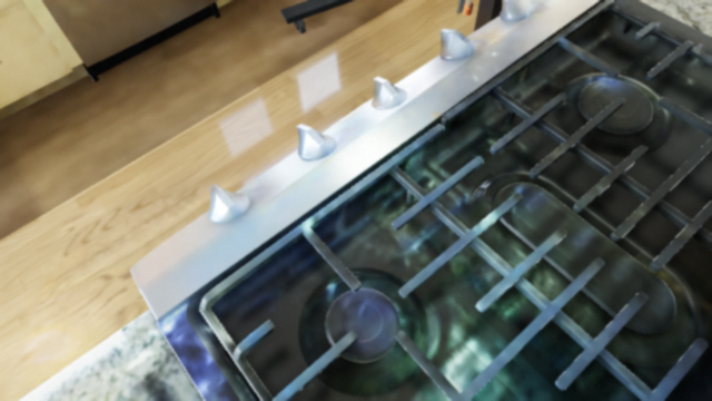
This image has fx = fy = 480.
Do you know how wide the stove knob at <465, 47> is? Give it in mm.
46 mm

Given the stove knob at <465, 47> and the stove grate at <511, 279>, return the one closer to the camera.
the stove grate

